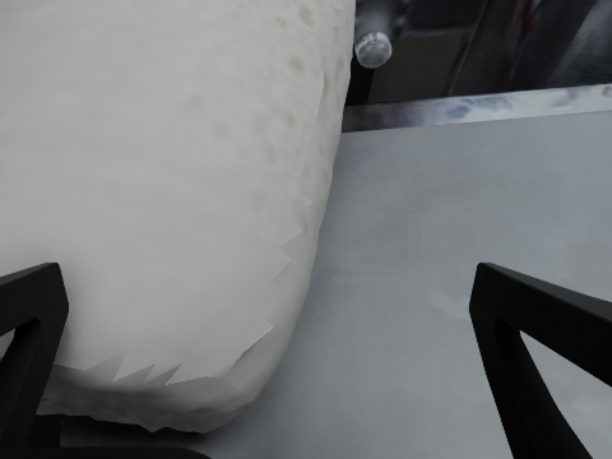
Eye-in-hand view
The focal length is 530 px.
Prompt: Judging from the image, how far is the spot at (193, 9) from the spot at (123, 328)? (Unit: inches) Use a full sentence.
Response: The 3D distance between the spot at (193, 9) and the spot at (123, 328) comes to 4.1 in.

Prompt: Distance of the spot at (231, 407) from the lens? (Unit: inches) Use a full sentence.
Response: The spot at (231, 407) has a depth from the camera of 6.5 in.

Prompt: the depth at the spot at (123, 328)? (Unit: inches) Use a full sentence.
Response: From where the picture was taken, the spot at (123, 328) is about 5.4 in away.

Prompt: Please compare the spot at (267, 198) and the spot at (304, 397) and say which is nearer to the camera. Use a full sentence.
Response: Comparing the spot at (267, 198) with the spot at (304, 397), the nearer to the camera is the spot at (267, 198).

Prompt: what is distance of the spot at (429, 402) to the camera
(Unit: inches) Use a full sentence.
Response: The estimated depth of the spot at (429, 402) from the camera is 9.1 in.

Prompt: Give the depth of the spot at (193, 9) relative to the camera. (Unit: inches) Use a full sentence.
Response: The camera depth at the spot at (193, 9) is 6.7 in.

Prompt: camera to the spot at (121, 367) distance pls
(Unit: inches) Use a full sentence.
Response: Looking through the camera, the spot at (121, 367) is about 5.4 in away.

Prompt: Estimate the distance that separates the spot at (231, 407) and the spot at (121, 367). (Unit: inches) Use a full sentence.
Response: The spot at (231, 407) and the spot at (121, 367) sit about 1.7 in from each other.

